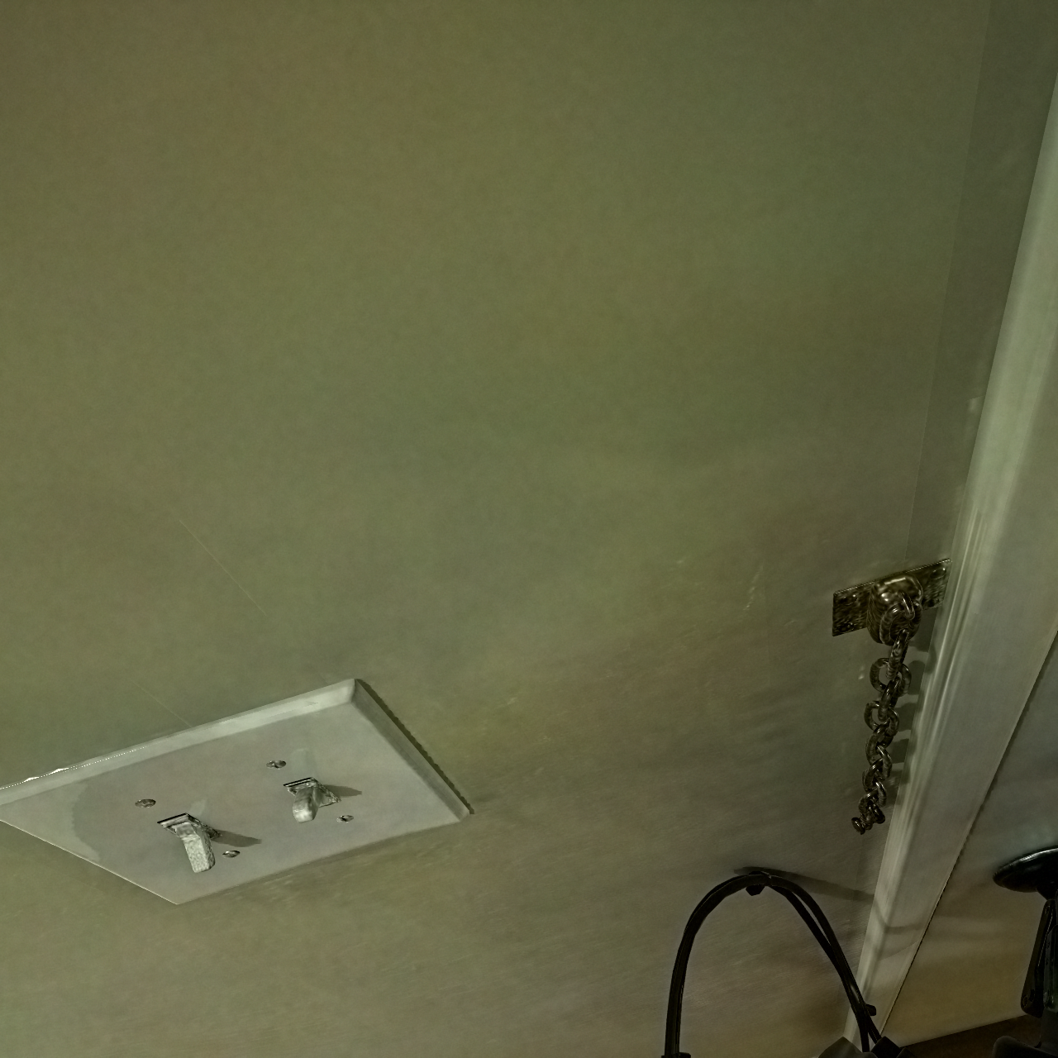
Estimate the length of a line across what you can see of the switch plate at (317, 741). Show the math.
Real size ≈ 12.6 cm
Edges: (64, 850), (415, 747)
Size in the image = √((415 - 64)² + (850 - 747)²) = 366 px
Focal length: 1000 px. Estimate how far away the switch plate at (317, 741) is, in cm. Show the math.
Depth = focal length × real size / size in the image = 1000 × 12.6 / 366 = 34.4 cm
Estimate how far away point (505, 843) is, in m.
0.437
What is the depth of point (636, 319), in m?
0.207
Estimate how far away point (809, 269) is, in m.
0.205
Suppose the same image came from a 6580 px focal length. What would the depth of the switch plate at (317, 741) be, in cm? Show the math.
Depth = focal length × real size / size in the image = 6580 × 12.6 / 366 = 226.5 cm
